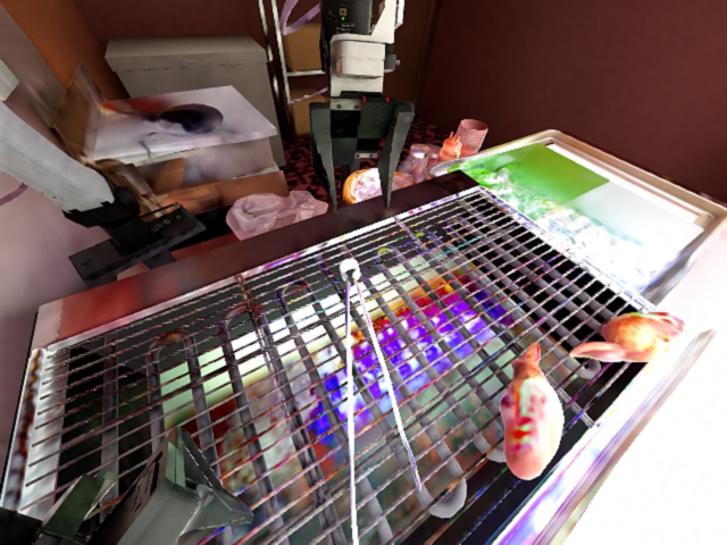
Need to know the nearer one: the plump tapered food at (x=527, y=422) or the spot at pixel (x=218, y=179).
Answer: the plump tapered food at (x=527, y=422)
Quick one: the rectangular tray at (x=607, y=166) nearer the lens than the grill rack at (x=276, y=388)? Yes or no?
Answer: no
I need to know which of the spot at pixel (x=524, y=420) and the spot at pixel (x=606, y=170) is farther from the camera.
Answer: the spot at pixel (x=606, y=170)
